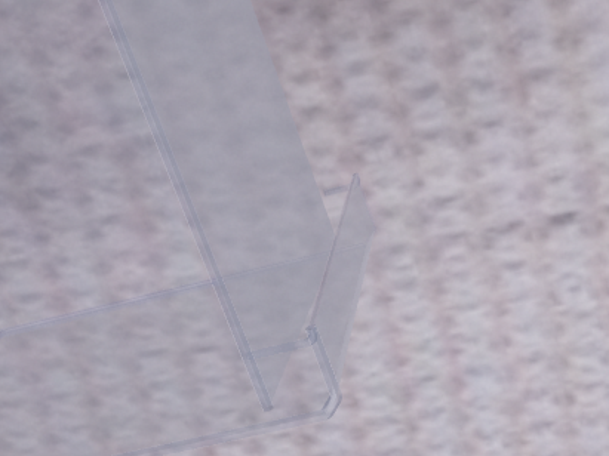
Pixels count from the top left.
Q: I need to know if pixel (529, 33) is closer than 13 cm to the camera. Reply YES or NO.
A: NO
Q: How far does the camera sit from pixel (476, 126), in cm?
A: 27.7 cm
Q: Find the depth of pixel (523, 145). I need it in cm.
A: 27.7 cm
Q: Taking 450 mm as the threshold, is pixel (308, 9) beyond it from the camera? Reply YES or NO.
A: NO
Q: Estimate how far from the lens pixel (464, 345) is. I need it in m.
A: 0.297 m
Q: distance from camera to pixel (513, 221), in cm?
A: 28.4 cm
